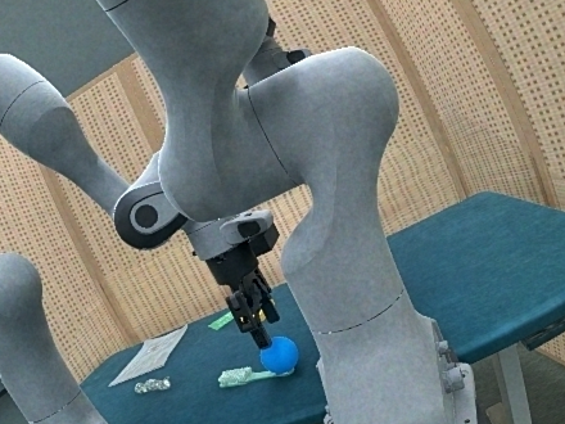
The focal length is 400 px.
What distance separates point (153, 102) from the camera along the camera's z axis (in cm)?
138.4

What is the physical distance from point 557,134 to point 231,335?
94.7cm

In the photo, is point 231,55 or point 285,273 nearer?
point 231,55

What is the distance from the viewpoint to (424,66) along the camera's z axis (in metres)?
1.23

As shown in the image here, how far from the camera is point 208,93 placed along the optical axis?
290 millimetres

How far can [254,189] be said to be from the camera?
366 millimetres

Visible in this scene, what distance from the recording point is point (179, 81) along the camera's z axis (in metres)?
0.28

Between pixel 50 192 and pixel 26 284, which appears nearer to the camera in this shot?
pixel 26 284

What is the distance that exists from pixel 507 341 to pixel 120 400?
83.5 centimetres

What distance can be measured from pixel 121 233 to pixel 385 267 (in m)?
0.36

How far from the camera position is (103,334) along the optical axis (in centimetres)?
134.4

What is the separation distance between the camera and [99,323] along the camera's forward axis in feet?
4.44

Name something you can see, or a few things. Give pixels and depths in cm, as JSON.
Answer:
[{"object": "blue ball", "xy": [285, 359], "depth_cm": 60.5}, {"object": "light green brush", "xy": [238, 374], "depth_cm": 67.1}]

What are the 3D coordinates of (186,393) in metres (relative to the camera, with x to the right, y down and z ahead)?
(-0.190, 0.362, 0.723)

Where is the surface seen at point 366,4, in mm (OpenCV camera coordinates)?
(309, -755, 1301)

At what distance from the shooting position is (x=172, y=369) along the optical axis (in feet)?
2.94

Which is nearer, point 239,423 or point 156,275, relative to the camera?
point 239,423

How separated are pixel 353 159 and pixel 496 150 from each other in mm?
930
